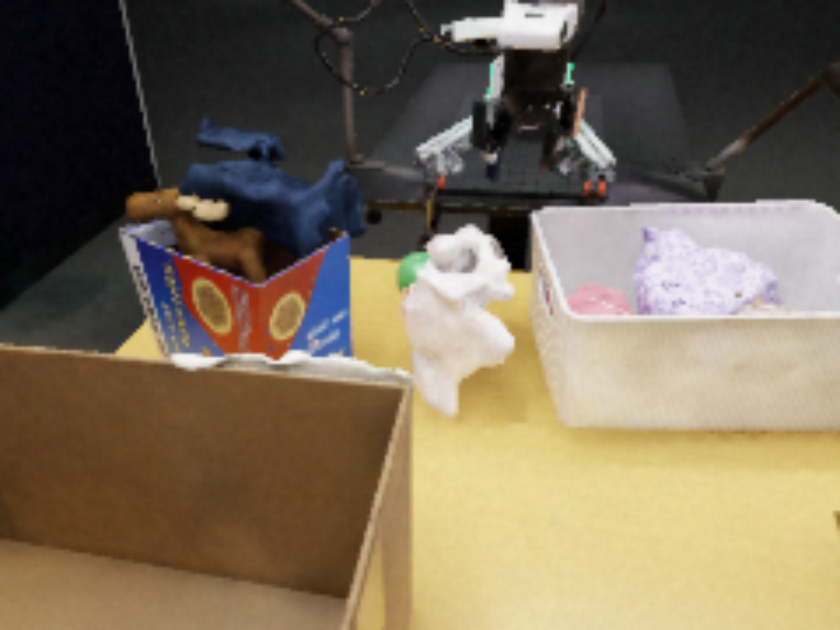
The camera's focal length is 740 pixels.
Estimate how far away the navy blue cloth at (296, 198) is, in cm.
87.7
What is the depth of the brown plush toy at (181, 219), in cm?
88.1
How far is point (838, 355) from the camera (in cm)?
79.0
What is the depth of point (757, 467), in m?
0.812
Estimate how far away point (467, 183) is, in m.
1.303
